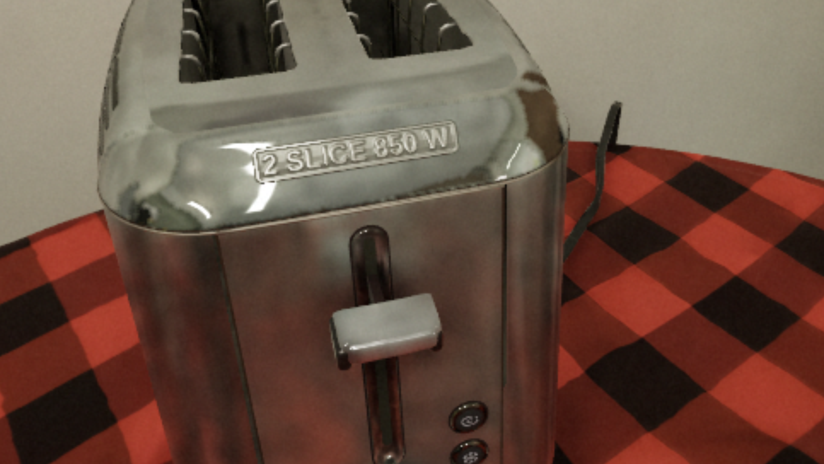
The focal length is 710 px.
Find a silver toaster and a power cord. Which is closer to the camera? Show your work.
Silver toaster: pixel (422, 191), depth ≈ 20.1 cm
Power cord: pixel (611, 121), depth ≈ 54.7 cm
Compare the depths: 20.1 < 54.7
Closer: silver toaster
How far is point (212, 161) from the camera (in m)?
0.187
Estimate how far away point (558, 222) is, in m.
0.232
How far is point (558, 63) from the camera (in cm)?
66.4
